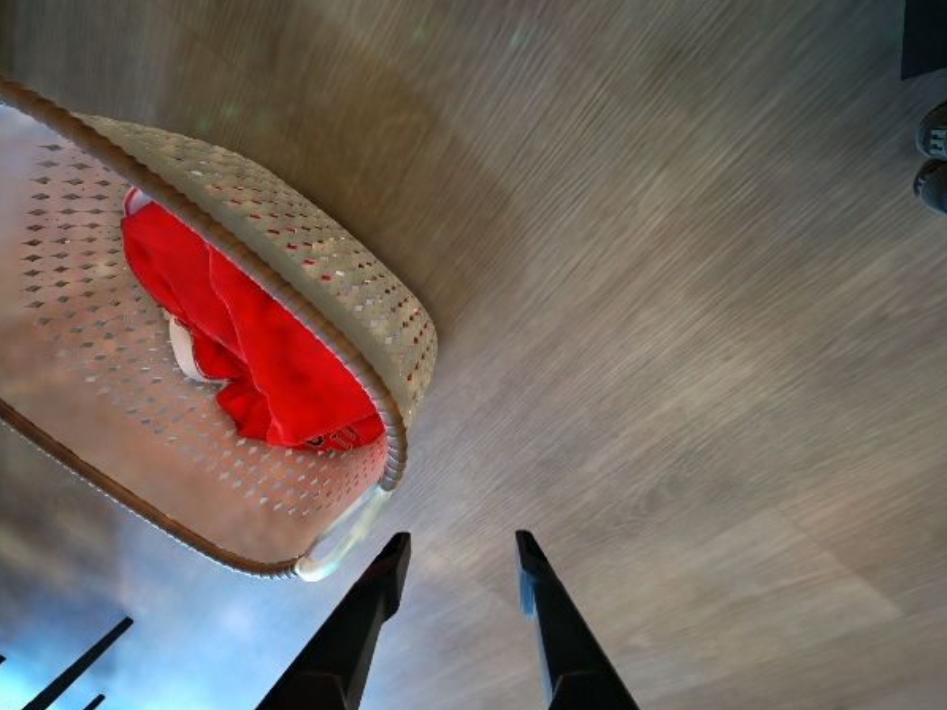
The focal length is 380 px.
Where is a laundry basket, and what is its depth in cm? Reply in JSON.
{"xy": [5, 137], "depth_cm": 19.8}
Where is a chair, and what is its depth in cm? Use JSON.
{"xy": [30, 707], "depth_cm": 59.6}
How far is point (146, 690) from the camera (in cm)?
85.0
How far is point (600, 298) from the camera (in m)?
0.292
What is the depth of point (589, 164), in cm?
25.7
